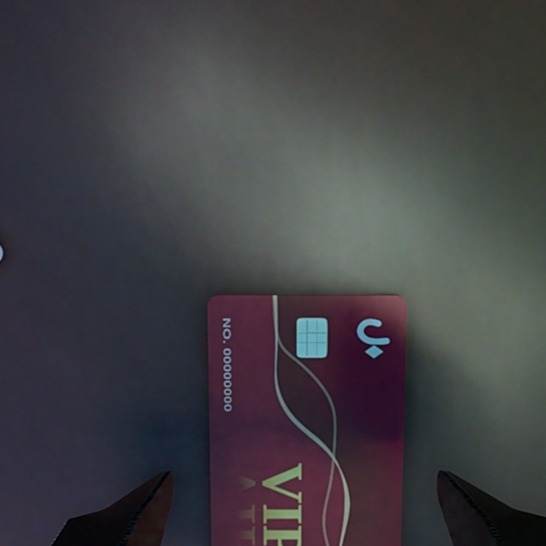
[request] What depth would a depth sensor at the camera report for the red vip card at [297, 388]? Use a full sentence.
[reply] Relative to the camera, the red vip card at [297, 388] sits at a depth of 168 mm.
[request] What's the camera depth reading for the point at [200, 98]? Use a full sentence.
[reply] Along the camera's viewing axis, the point at [200, 98] is 160 mm out.
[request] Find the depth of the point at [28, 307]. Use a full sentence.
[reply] The camera depth at the point at [28, 307] is 169 mm.
